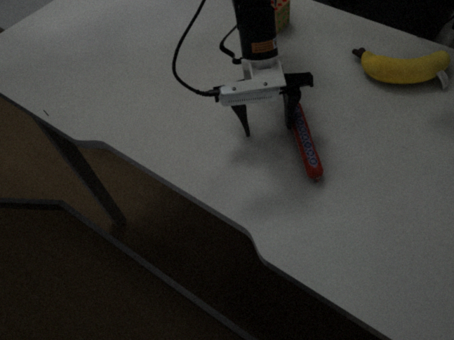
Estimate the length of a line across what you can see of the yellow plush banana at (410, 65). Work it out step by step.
True size ≈ 15.9 cm
Edges: (361, 61), (444, 69)
Size in the image = √((444 − 361)² + (69 − 61)²) = 83 px
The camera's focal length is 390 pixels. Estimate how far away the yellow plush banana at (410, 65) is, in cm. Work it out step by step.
Distance from the camera = focal length × true size ÷ size in the image = 390 × 15.9 ÷ 83 = 74.7 cm
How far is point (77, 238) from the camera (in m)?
1.408
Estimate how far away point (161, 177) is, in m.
0.659
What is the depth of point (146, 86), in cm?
78.5
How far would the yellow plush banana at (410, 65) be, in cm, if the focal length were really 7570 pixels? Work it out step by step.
Distance from the camera = focal length × true size ÷ size in the image = 7570 × 15.9 ÷ 83 = 1450.2 cm
